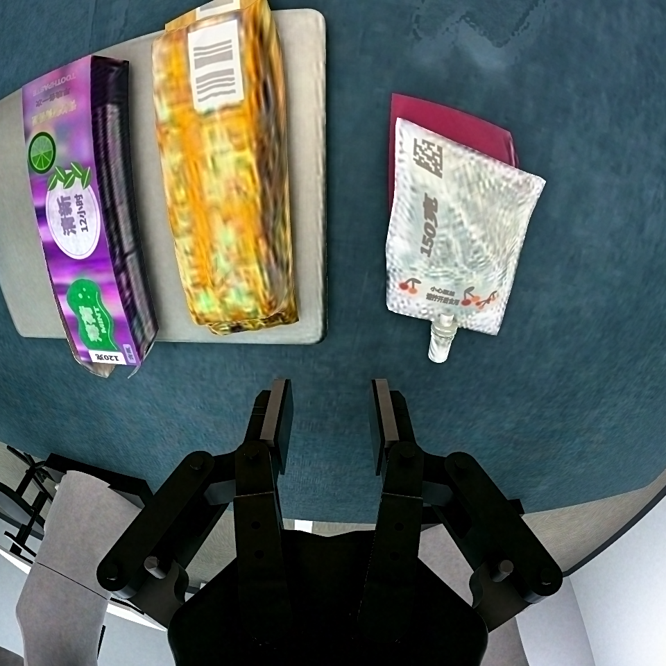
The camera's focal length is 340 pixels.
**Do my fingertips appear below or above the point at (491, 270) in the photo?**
The fingertips appear below the point at (491, 270) in the photo.

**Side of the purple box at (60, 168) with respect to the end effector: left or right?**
It's left for the purple box at (60, 168).

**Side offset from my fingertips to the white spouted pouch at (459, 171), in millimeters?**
About 64mm right, I think.

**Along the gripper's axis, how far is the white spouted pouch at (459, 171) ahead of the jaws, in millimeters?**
Around 62mm forward.

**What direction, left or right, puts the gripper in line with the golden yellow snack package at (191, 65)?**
Left, that's it.

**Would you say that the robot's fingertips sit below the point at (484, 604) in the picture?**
No.

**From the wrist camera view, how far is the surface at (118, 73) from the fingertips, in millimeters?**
Close to 213mm.

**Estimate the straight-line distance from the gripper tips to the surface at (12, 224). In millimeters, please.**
The gap is 282mm.

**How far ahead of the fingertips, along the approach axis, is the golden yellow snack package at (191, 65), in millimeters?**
Estimated 45mm.

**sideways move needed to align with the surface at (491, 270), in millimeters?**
It's 94mm right.

